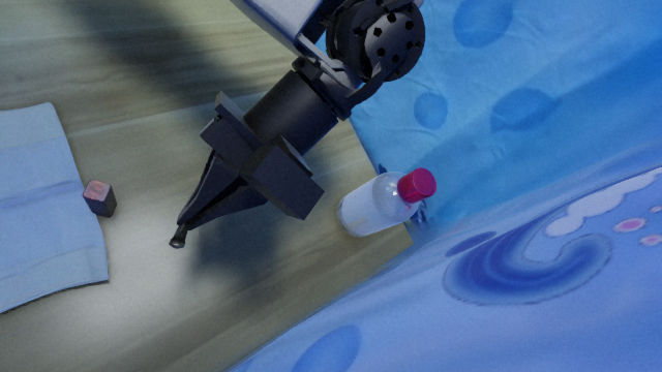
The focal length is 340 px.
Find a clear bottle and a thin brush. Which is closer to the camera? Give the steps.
Clear bottle: at (358, 210), depth ~ 50.3 cm
Thin brush: at (178, 244), depth ~ 26.2 cm
Depths: 26.2 < 50.3
Answer: thin brush
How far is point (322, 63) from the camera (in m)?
0.262
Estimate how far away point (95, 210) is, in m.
0.393
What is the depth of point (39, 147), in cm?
40.9
